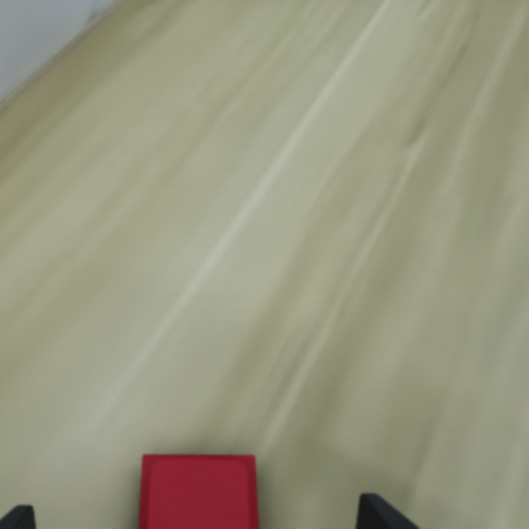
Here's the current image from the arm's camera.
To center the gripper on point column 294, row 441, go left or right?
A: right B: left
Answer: A
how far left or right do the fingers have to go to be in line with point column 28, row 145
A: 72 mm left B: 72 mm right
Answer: A
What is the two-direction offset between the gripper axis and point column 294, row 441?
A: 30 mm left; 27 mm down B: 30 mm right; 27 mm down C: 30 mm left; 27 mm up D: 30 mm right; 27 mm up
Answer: B
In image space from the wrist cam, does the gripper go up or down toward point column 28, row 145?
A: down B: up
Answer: B
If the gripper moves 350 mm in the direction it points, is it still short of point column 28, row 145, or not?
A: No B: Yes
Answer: A
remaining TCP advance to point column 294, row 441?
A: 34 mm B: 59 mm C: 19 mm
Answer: B
